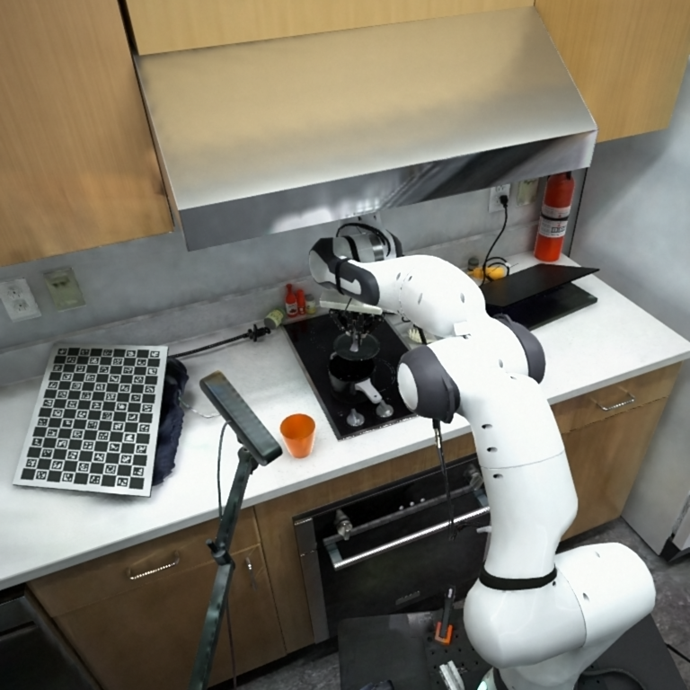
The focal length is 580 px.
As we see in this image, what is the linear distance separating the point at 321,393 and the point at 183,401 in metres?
0.347

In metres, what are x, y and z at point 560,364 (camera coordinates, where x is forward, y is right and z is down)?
(1.511, 0.559, 0.050)

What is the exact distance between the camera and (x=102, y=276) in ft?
4.894

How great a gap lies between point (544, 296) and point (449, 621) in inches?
38.73

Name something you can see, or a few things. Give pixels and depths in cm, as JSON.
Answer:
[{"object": "fire extinguisher", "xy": [564, 184], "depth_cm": 174.4}, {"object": "black pot", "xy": [355, 388], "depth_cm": 138.3}, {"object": "calibration board", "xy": [75, 446], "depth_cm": 129.9}]

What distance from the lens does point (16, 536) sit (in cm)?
117.3

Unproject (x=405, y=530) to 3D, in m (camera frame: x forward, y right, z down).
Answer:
(1.512, 0.158, 0.483)

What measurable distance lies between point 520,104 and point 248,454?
2.560 ft

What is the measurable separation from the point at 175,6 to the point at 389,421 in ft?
3.034

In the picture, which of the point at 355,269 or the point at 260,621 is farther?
the point at 260,621

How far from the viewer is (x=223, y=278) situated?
162.2 cm

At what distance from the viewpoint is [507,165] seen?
1.029 m

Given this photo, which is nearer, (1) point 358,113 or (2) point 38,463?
(1) point 358,113

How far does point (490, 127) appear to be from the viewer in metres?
1.014

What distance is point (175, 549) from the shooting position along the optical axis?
1255 millimetres

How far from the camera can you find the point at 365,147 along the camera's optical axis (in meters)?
0.956

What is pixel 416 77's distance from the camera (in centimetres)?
102.1

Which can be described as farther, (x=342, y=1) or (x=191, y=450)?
(x=191, y=450)
